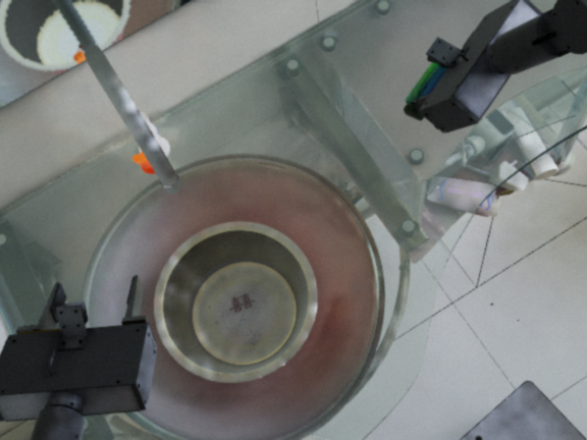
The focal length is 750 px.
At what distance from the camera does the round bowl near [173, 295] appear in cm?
107 centimetres

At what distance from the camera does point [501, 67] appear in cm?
82 centimetres

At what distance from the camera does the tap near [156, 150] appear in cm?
78 centimetres

